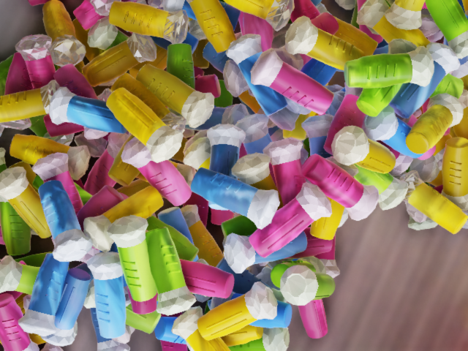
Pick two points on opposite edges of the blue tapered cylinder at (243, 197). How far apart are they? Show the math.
Real size ≈ 5.6 cm
Opposite edges: (193, 175), (274, 212)
Size in the image = √((274 − 193)² + (212 − 175)²) = 89 px
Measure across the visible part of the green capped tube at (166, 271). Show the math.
Real size ≈ 5.5 cm
Opposite edges: (154, 229), (178, 312)
Size in the image = √((178 − 154)² + (312 − 229)²) = 86 px
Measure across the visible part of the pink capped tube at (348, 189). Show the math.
Real size ≈ 5.5 cm
Opposite edges: (310, 155), (372, 211)
Size in the image = √((372 − 310)² + (211 − 155)²) = 84 px
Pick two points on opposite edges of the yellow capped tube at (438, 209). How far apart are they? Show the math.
Real size ≈ 5.7 cm
Opposite edges: (400, 177), (460, 229)
Size in the image = √((460 − 400)² + (229 − 177)²) = 79 px
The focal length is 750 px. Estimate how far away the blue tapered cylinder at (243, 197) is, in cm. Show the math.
Distance from the camera = focal length × real size / size in the image = 750 × 5.6 / 89 = 47.2 cm
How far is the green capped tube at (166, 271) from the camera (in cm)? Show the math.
Distance from the camera = focal length × real size / size in the image = 750 × 5.5 / 86 = 48.0 cm
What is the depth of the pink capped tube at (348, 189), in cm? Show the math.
Distance from the camera = focal length × real size / size in the image = 750 × 5.5 / 84 = 49.1 cm
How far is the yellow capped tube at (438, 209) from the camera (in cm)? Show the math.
Distance from the camera = focal length × real size / size in the image = 750 × 5.7 / 79 = 54.1 cm
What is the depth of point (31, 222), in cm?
53.3
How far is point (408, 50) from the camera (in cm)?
49.8
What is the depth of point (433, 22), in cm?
53.2
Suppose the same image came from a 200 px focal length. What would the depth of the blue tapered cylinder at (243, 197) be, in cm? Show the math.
Distance from the camera = focal length × real size / size in the image = 200 × 5.6 / 89 = 12.6 cm
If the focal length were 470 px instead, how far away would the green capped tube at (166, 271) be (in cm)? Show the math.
Distance from the camera = focal length × real size / size in the image = 470 × 5.5 / 86 = 30.1 cm
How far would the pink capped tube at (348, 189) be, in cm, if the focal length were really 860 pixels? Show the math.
Distance from the camera = focal length × real size / size in the image = 860 × 5.5 / 84 = 56.3 cm
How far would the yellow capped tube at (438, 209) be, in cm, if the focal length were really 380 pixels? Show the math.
Distance from the camera = focal length × real size / size in the image = 380 × 5.7 / 79 = 27.4 cm
